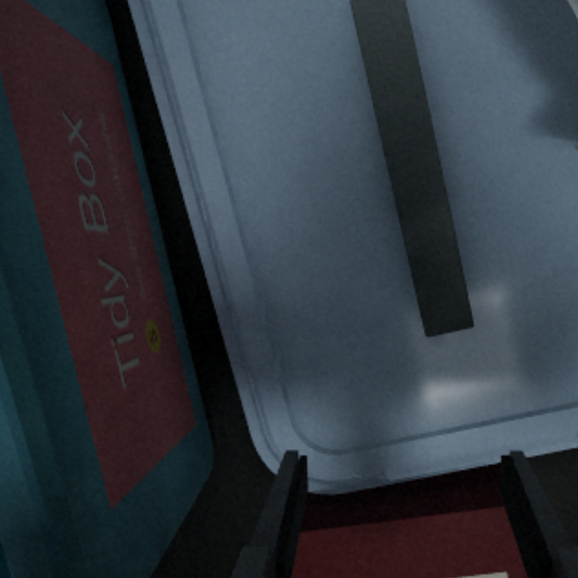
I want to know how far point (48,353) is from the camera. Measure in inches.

Around 6.3in.

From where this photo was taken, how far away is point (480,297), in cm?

Around 21.9cm.

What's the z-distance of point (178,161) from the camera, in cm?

Around 24.2cm.

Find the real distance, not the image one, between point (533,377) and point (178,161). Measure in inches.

Around 6.8in.

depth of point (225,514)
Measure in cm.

Around 27.8cm.

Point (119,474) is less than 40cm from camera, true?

Yes.

